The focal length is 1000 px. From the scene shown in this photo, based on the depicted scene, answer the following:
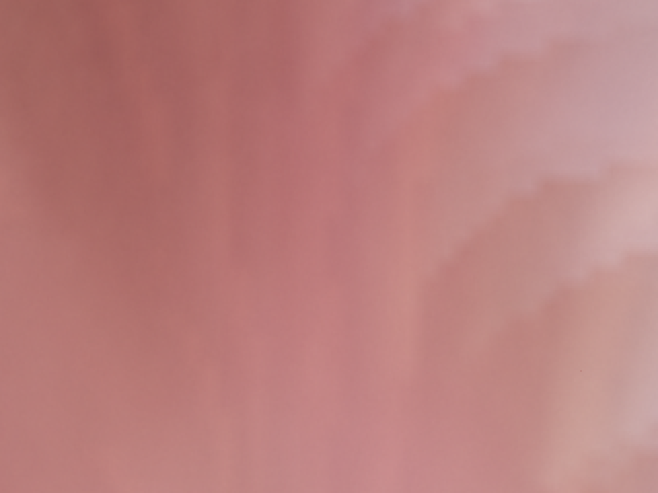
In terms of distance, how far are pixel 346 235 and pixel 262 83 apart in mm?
18

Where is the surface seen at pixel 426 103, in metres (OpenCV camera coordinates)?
(0.008, -0.012, 0.085)

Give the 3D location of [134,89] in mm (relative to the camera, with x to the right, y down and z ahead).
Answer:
(-17, -13, 85)

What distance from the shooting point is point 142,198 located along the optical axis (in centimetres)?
9.2

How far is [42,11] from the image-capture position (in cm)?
7.8

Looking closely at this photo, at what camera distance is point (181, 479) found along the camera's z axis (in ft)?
0.378

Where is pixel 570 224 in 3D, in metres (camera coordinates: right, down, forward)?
(0.020, -0.002, 0.083)

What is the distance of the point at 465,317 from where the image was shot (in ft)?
0.315

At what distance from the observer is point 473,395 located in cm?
10.1

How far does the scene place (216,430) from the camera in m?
0.113

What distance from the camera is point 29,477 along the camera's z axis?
9.7cm

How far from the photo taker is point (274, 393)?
111 mm

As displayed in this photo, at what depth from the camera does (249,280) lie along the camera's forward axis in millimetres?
100
